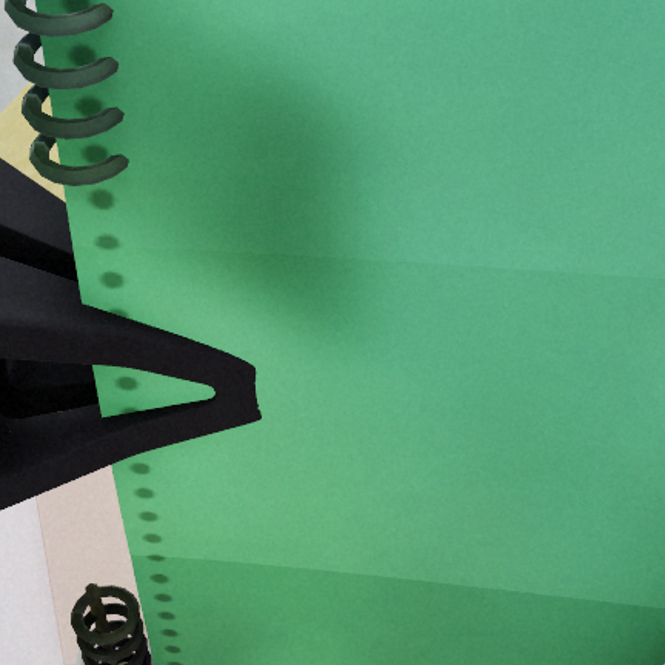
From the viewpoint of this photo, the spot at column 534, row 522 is 11.8 inches away.
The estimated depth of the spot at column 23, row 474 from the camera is 11.0 inches.
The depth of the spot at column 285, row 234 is 9.6 inches.
